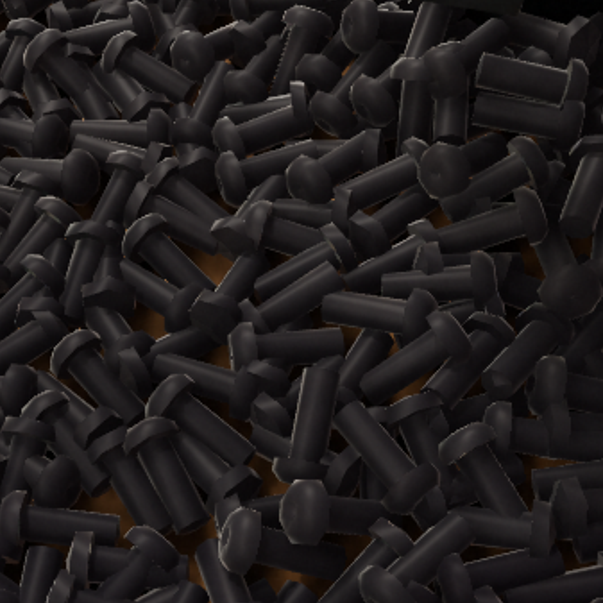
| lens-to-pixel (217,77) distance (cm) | 17.6 |
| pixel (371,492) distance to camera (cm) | 14.3 |
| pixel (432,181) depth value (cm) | 16.3 |
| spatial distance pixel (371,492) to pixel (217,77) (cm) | 7.1 |
